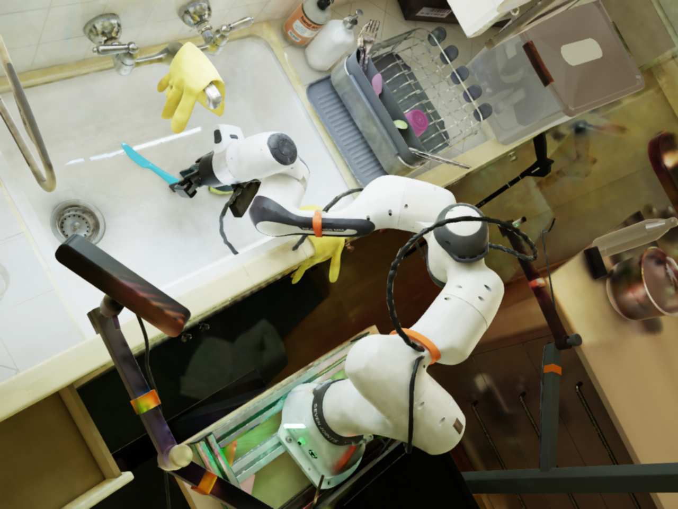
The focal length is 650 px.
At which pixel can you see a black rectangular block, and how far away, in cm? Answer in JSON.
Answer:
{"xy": [601, 270], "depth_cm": 197.6}

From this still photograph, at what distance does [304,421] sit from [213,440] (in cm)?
18.4

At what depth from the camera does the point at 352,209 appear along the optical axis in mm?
1319

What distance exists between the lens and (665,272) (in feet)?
6.553

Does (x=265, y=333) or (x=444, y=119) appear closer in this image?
(x=444, y=119)

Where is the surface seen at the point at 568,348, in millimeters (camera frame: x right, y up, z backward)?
(512, -209, -1448)

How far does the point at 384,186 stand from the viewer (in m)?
1.324

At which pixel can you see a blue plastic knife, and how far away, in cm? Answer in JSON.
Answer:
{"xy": [127, 148], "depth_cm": 148.6}

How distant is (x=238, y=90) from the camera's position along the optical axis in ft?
5.466

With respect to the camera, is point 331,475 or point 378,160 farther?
point 378,160

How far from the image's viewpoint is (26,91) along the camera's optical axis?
1.247 meters

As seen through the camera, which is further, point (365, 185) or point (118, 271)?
point (365, 185)

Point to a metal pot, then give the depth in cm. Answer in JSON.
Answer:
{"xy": [633, 280], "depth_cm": 188.9}

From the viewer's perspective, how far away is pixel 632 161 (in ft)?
7.658

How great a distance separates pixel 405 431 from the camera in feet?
3.690

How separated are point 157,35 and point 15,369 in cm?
73.6

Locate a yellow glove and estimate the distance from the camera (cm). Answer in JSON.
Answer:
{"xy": [195, 71], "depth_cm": 120.3}

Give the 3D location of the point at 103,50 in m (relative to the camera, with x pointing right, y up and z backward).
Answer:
(-0.409, 0.354, -1.122)

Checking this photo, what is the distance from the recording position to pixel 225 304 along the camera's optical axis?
4.791 ft

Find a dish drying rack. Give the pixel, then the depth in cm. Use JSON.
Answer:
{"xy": [448, 51], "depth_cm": 174.9}

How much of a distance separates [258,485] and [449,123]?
1112 millimetres

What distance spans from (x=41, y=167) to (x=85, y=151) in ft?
0.336
